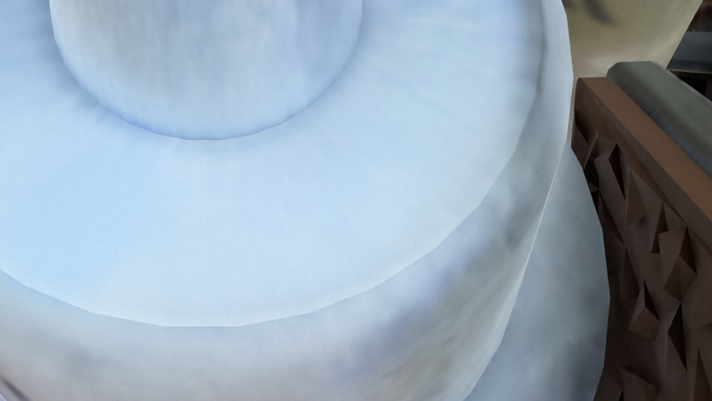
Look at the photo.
Looking at this photo, what's the depth of pixel 704,201?
Pixel 704,201 sits about 2.4 inches away.
What's the z-distance of pixel 405,330 from the camera?
That's 1.7 inches.
What depth does the camera see pixel 47,166 at?
Close to 1.7 inches.
Does pixel 102,195 lie beyond 0.8 inches of the camera?
Yes.
Is the distance from the camera to pixel 443,294 smaller than the distance from the camera to pixel 653,330?
Yes.
How much is the distance from pixel 704,201 to pixel 102,195?
I get 1.3 inches.
Distance from camera to pixel 654,106: does it exceed 7 inches?
No.
